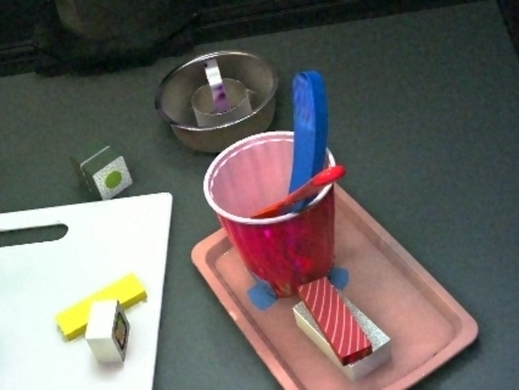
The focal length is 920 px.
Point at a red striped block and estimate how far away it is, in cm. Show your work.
Location: (331, 306)
Endpoints: (320, 329), (349, 312)
Apparent size = √((349 - 320)² + (329 - 312)²) = 34 px
True size ≈ 2.5 cm
Distance = focal length × true size / apparent size = 920 × 2.5 / 34 = 67.6 cm
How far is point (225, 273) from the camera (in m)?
0.771
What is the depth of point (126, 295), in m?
0.761
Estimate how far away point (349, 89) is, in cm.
91.2
